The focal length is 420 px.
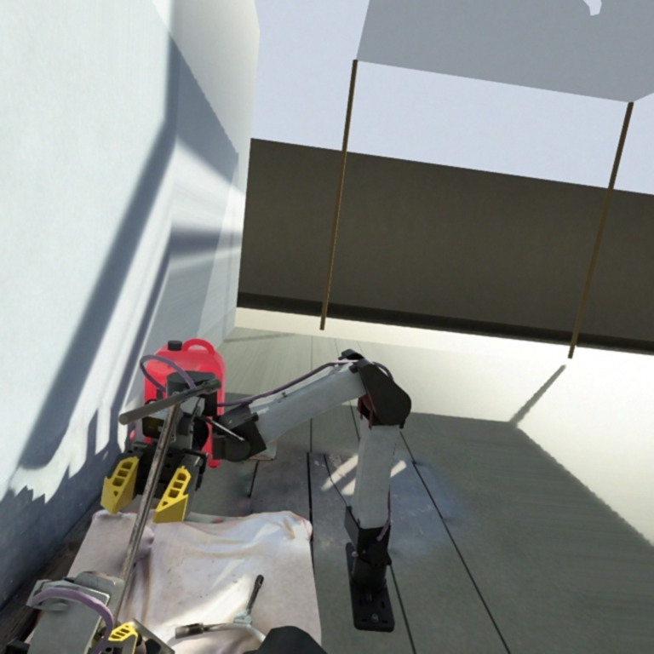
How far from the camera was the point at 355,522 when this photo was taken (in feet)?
2.426

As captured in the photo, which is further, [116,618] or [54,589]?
[116,618]

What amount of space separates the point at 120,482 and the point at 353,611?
48.6 centimetres

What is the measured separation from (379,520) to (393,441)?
0.148 m

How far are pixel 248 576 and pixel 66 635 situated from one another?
17.47 inches

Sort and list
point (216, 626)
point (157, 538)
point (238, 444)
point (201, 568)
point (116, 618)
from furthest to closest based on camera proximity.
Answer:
1. point (157, 538)
2. point (201, 568)
3. point (216, 626)
4. point (238, 444)
5. point (116, 618)

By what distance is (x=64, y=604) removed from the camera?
0.389 meters

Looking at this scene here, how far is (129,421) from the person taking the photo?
364mm

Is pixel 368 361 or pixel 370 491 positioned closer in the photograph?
pixel 368 361

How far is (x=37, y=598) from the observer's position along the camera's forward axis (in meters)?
0.356

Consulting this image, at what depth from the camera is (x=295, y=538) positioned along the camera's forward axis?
894mm

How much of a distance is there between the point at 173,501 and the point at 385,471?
377 mm

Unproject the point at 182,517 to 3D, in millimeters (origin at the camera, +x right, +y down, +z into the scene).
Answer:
(-168, 222, 483)

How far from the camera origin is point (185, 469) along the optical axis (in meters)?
0.506

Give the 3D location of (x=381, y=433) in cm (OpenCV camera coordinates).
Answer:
(9.2, 17.9, 69.4)

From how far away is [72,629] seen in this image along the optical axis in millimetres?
381

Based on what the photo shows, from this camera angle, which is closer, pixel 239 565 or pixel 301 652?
pixel 301 652

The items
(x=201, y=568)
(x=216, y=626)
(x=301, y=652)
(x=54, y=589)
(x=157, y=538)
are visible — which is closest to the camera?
(x=301, y=652)

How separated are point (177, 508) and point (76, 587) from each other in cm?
11.1

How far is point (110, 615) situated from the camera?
13.09 inches

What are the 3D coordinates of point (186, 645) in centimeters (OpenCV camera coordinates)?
(-21.2, 48.2, 62.9)

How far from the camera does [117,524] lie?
0.861m

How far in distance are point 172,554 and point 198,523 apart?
0.329 ft
